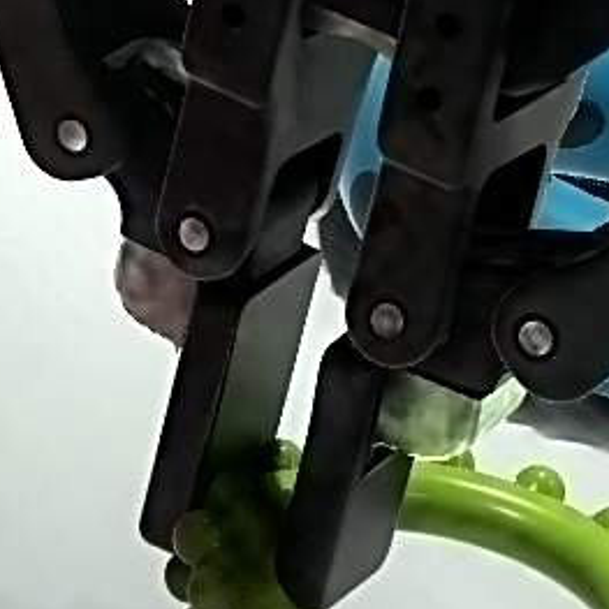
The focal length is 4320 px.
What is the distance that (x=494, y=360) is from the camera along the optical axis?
50.3 centimetres

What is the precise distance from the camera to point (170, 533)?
0.529 meters

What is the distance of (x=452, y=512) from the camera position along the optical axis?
1.783ft

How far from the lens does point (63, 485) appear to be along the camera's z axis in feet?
1.926

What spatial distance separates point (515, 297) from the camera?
1.615 ft

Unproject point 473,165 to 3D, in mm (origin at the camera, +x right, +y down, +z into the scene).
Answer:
(19, -16, 488)

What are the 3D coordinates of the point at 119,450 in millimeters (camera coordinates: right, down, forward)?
(-26, 20, 599)

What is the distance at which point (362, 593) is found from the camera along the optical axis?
58.2 cm

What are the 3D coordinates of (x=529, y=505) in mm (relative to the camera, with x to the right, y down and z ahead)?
(28, 25, 543)

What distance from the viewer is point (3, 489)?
0.582 metres

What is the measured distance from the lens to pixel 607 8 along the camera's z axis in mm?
479

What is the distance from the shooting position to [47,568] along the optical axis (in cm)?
56.8
